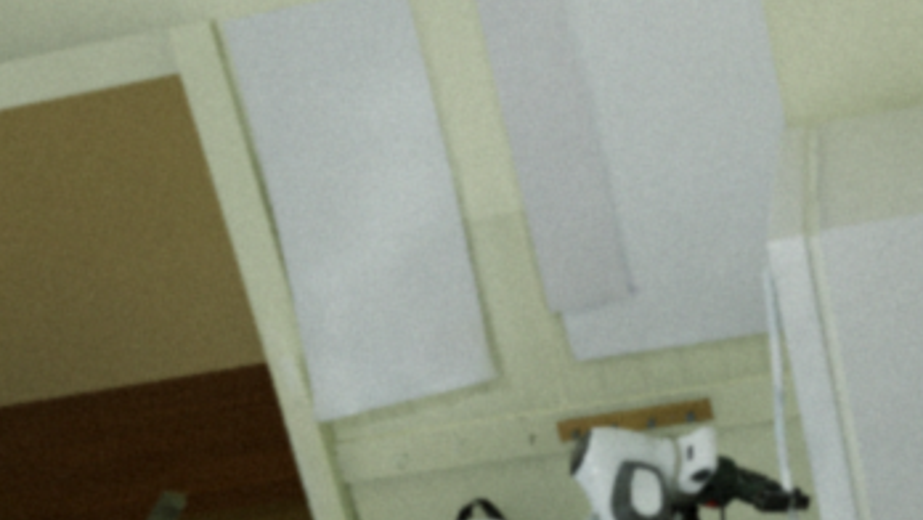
The width of the large paper sheet near x=375, y=226 is 0.38 meters.
The large paper sheet near x=375, y=226 has a depth from the camera of 2.67 meters.
Measured along its longest side, the large paper sheet near x=375, y=226 is about 0.81 meters.
Taking depth into account, the paper sheet near x=667, y=157 and the large paper sheet near x=375, y=226 are 0.60 meters apart.
